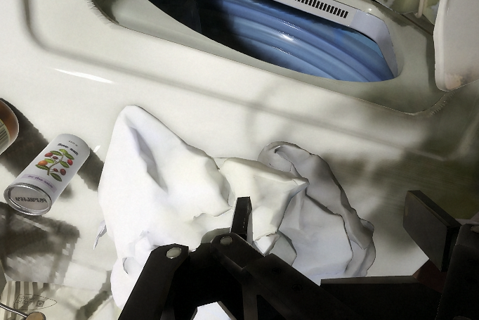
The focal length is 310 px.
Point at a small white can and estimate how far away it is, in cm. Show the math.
Position in the image: (57, 155)
Edges: (33, 160), (63, 189)
Apparent span = √((63 − 33)² + (189 − 160)²) = 42 px
True span ≈ 4.1 cm
Depth = focal length × true span ÷ apparent span = 310 × 4.1 ÷ 42 = 30.3 cm
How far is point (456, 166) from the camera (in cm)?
41.6
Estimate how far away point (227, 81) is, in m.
0.363
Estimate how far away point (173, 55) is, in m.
0.349
